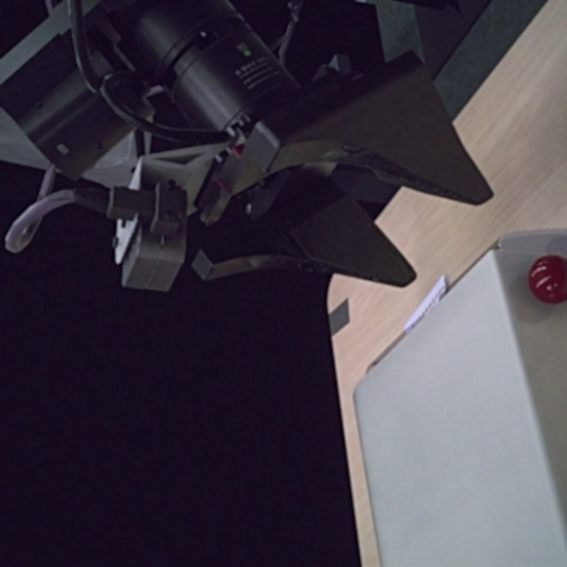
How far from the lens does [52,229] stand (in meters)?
1.811

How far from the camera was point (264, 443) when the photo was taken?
1748 mm

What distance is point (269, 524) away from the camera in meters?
1.725

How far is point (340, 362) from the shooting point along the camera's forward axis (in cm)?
98.0

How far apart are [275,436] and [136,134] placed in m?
1.151

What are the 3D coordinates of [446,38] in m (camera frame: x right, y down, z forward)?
(0.320, -0.480, 2.265)

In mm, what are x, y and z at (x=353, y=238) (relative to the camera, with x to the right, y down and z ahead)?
(40, -25, 652)

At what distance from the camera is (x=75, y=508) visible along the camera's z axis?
1.614 m

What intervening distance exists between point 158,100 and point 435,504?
5.027ft

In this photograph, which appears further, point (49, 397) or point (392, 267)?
point (49, 397)

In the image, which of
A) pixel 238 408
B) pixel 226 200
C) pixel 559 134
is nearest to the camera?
pixel 226 200

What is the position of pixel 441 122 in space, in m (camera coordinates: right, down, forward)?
(0.078, -0.080, 0.573)

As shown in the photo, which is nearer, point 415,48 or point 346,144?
point 346,144

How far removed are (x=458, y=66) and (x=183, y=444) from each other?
0.972 metres

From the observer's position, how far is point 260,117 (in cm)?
56.6

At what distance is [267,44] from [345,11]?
209 millimetres

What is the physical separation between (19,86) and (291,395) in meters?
1.246

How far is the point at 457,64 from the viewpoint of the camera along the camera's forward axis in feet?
7.319

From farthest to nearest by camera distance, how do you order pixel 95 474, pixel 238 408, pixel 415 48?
pixel 415 48 > pixel 238 408 > pixel 95 474

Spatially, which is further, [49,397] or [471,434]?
[49,397]

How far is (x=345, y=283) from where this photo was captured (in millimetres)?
985

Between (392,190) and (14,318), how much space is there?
2.643 feet

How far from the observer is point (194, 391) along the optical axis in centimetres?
173.9
